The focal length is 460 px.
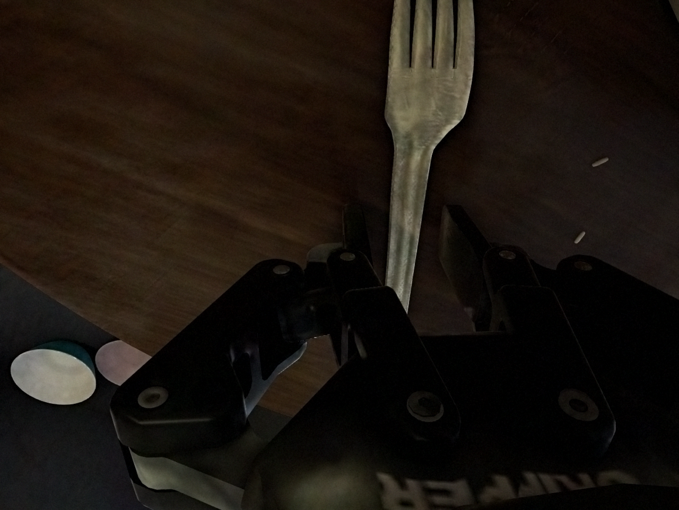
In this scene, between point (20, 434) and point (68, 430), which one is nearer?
point (20, 434)

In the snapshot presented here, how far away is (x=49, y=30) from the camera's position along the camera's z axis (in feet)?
0.451

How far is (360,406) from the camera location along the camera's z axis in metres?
0.082

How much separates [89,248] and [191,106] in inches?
2.88

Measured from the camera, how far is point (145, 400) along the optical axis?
8.1cm

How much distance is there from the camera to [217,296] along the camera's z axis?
195 millimetres

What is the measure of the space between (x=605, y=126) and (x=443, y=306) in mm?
94

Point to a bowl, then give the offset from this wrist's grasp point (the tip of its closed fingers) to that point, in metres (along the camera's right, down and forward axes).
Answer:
(48, 368), offset (-0.711, 0.279, 0.904)

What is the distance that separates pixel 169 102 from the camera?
151 millimetres

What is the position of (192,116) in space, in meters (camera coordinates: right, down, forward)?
(-0.050, -0.047, 0.154)

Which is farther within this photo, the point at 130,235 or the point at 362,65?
the point at 130,235

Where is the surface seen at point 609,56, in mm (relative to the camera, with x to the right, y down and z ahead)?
(89, -66, 151)

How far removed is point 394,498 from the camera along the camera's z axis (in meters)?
0.067

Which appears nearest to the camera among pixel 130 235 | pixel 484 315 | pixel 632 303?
pixel 632 303

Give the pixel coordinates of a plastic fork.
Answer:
(421,115)

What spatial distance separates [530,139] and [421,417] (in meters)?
0.128

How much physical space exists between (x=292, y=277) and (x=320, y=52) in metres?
0.076

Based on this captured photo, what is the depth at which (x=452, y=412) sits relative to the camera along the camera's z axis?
0.074m

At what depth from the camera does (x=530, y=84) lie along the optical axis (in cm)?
15.4
